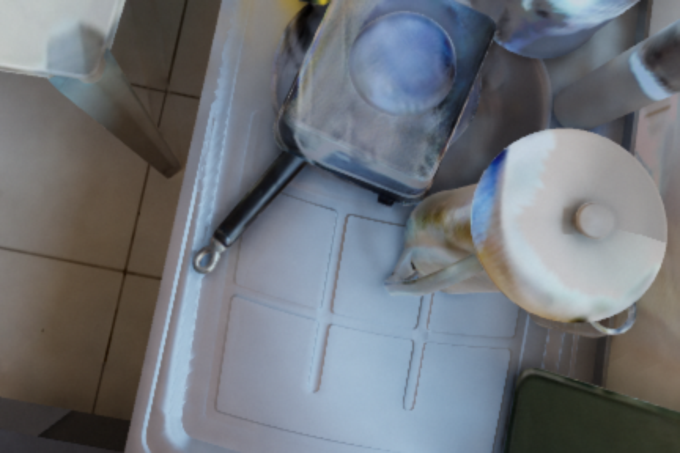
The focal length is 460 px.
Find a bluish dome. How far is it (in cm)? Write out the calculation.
Location: (389, 69)
Edges: (348, 63), (456, 63)
Span in pixels = 456 − 348 = 108 px
True span ≈ 10.9 cm
Depth = focal length × true span ÷ span in pixels = 460 × 10.9 ÷ 108 = 46.4 cm
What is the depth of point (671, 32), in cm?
42.6
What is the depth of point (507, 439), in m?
0.553
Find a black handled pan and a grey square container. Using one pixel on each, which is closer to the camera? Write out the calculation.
Black handled pan: at (233, 220), depth ≈ 54.3 cm
Grey square container: at (381, 165), depth ≈ 48.9 cm
Comparison: 48.9 < 54.3
Closer: grey square container
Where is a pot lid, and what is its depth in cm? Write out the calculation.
Location: (539, 217)
Edges: (471, 225), (667, 225)
Span in pixels = 667 − 471 = 196 px
True span ≈ 15.9 cm
Depth = focal length × true span ÷ span in pixels = 460 × 15.9 ÷ 196 = 37.3 cm
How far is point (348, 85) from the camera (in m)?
0.491
